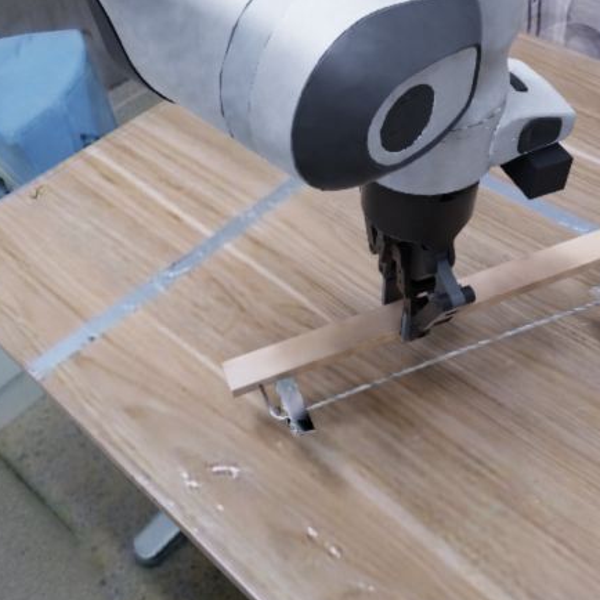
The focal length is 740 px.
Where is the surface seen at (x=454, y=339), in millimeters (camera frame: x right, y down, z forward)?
(135, 34, 647)

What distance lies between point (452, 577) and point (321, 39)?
1.274 feet

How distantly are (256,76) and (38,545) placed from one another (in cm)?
135.7

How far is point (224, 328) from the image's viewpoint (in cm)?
66.7

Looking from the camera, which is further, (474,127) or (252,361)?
(252,361)

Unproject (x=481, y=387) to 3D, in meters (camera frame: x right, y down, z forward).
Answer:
(0.151, 0.072, 0.615)

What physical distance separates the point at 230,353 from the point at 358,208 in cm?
21.5

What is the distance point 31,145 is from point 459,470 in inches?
46.28

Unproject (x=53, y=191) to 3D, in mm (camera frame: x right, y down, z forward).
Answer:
(-269, -119, 798)

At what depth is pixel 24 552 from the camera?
56.20 inches

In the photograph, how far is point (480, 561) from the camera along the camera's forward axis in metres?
0.526

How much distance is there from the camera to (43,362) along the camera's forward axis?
25.72 inches

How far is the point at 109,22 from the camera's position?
35.4 centimetres

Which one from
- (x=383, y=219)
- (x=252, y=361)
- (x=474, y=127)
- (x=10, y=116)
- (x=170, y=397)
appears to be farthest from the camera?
(x=10, y=116)

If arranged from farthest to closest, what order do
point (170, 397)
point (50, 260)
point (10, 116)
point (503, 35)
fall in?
point (10, 116) > point (50, 260) > point (170, 397) > point (503, 35)

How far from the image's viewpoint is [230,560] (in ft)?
1.754

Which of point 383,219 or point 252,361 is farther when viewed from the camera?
point 252,361

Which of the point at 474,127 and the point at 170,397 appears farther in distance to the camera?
the point at 170,397

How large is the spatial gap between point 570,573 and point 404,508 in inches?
4.73

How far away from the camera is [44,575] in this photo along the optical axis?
1397mm

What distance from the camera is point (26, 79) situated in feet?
4.932

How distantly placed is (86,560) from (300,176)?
1.285 m

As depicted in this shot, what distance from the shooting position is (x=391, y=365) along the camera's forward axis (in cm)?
63.3
